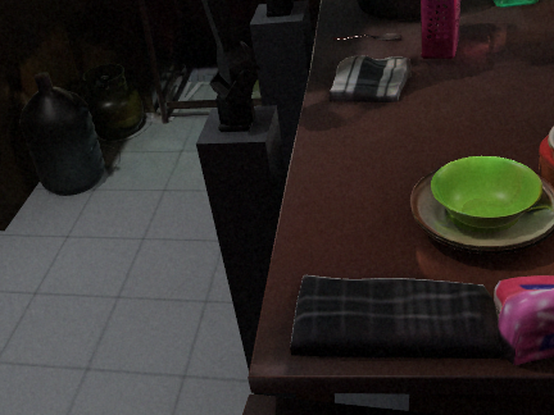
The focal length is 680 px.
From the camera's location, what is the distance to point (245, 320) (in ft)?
5.32

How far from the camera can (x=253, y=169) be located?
1341 mm

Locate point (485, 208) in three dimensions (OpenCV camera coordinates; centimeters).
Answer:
(30.7, 0.1, 102.0)

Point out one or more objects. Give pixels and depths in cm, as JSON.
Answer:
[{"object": "dark checked cloth", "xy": [350, 313], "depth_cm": 88.6}, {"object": "pink plastic basket", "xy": [448, 45], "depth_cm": 144.2}, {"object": "lime green bowl", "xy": [491, 192], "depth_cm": 104.0}]

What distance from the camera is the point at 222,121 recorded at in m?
1.34

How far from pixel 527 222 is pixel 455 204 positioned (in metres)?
0.10

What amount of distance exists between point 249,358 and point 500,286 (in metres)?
0.95

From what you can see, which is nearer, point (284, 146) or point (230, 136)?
point (230, 136)

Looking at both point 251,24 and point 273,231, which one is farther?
point 251,24

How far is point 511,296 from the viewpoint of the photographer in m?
0.82

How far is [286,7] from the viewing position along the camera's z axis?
178.2cm

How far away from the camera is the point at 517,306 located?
79.0cm

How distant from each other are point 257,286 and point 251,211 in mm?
217

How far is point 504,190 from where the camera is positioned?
1032 millimetres

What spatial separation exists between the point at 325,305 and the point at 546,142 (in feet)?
1.45

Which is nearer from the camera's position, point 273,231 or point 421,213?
point 421,213

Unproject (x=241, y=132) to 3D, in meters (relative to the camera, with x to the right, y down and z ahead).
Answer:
(-0.070, -0.149, 1.334)

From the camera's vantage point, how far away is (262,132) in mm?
1324
